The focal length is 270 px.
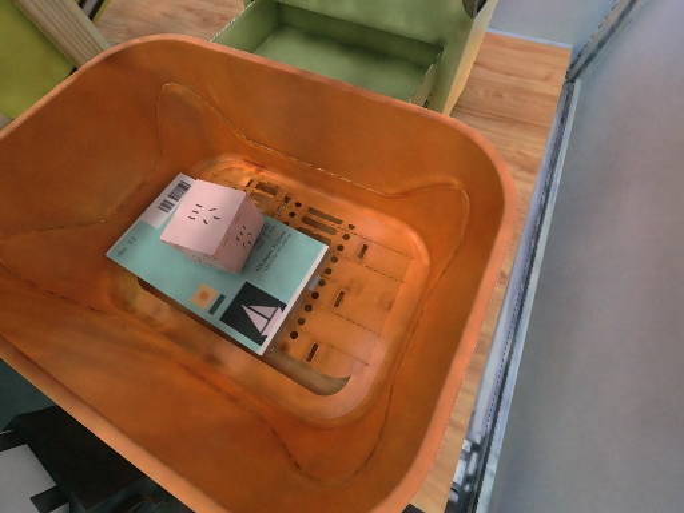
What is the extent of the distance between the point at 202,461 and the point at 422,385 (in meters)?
0.127

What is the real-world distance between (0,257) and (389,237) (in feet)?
1.169

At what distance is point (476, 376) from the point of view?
28.6 cm

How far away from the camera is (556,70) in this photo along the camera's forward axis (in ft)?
1.468

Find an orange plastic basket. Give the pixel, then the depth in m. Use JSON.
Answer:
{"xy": [380, 432], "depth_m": 0.185}

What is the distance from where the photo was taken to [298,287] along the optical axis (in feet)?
0.928

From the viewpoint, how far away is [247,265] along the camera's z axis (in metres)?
0.295

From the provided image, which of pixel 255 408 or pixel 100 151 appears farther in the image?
pixel 100 151

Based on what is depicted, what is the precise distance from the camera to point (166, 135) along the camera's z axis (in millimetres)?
324

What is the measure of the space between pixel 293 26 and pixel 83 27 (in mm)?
244

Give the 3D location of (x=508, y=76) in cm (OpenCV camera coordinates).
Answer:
(27.7, -30.0, 44.8)

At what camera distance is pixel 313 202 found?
0.347 meters

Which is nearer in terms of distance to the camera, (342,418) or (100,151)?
(342,418)

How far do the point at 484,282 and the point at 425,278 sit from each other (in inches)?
5.86

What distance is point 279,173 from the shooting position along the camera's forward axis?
0.363m

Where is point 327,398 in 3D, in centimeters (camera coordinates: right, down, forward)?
(-1.4, 13.9, 26.3)

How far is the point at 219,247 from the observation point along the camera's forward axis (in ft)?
0.799

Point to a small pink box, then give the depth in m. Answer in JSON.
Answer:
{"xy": [210, 227], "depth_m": 0.249}
